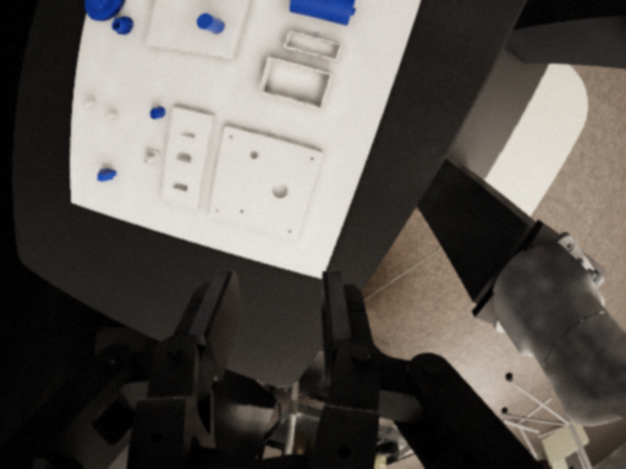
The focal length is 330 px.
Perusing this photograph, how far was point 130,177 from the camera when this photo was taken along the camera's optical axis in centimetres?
36.6

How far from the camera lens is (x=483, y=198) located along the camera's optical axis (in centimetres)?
50.5

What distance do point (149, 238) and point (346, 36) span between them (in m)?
0.355

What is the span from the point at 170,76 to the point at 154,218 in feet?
0.594

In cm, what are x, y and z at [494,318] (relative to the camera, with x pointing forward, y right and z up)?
(43.1, 27.6, -12.7)

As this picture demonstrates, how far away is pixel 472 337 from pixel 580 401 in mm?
1495

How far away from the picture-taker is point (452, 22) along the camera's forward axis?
274 millimetres

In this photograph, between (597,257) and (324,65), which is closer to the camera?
(324,65)

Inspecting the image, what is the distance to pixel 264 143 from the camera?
1.096ft

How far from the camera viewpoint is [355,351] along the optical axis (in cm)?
8.0

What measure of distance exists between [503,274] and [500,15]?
1.089ft

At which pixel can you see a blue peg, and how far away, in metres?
(206, 22), 0.242 metres

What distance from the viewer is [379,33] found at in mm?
282

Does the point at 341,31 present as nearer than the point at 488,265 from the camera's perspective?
Yes

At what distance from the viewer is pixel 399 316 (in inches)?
58.21

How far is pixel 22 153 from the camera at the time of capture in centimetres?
35.7

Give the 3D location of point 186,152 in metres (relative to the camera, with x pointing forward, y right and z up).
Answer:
(0.341, -0.143, 0.093)

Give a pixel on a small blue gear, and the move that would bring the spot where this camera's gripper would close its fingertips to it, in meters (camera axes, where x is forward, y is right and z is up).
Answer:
(120,25), offset (0.142, -0.199, 0.255)

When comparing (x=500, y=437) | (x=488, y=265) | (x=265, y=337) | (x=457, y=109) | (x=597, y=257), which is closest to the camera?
(x=500, y=437)
